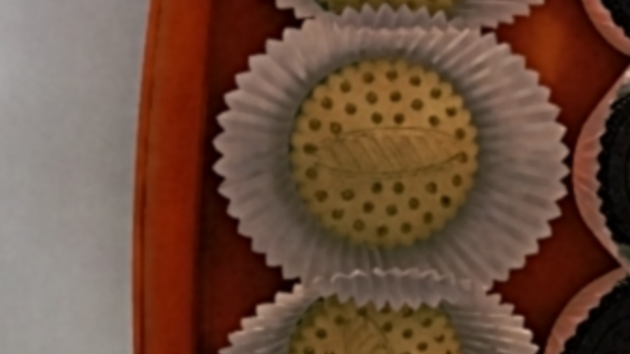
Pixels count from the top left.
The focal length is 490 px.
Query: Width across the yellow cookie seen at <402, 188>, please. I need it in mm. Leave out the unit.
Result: 48
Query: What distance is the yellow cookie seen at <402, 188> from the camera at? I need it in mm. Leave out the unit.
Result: 122
